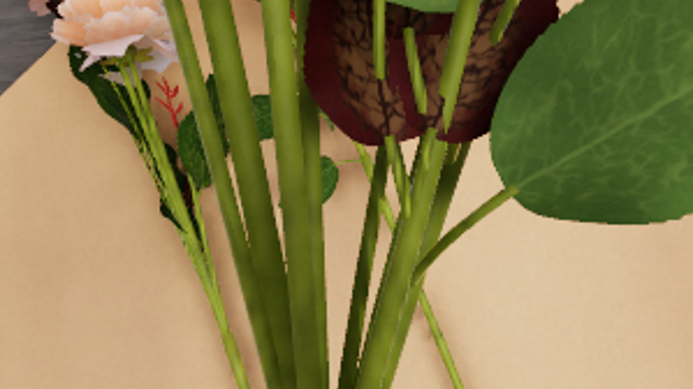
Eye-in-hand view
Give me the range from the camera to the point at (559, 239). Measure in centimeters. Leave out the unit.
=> 27.2
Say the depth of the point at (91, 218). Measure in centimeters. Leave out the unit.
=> 25.7
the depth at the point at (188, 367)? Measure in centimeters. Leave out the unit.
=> 24.9
